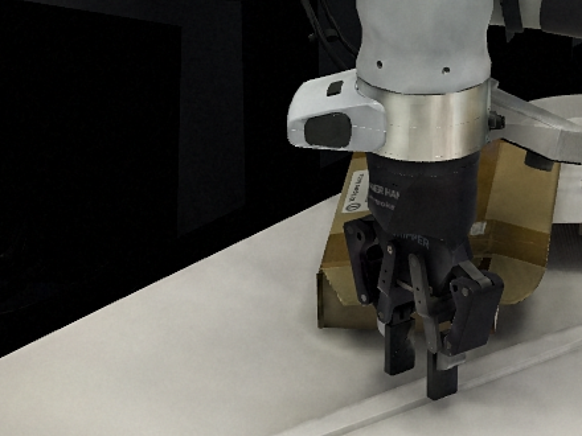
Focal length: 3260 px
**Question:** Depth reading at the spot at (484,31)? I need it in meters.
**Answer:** I'd estimate 2.07 m.

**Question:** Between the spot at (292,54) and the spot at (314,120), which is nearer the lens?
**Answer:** The spot at (314,120) is in front.

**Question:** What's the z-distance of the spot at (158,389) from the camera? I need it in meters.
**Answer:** Its depth is about 2.23 m.

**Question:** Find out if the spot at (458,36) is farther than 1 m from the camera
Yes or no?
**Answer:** yes

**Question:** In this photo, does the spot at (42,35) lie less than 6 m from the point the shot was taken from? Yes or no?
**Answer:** yes

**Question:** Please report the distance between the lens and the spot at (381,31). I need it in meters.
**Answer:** 2.06 m.

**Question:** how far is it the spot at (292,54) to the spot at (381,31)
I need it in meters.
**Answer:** ~1.67 m

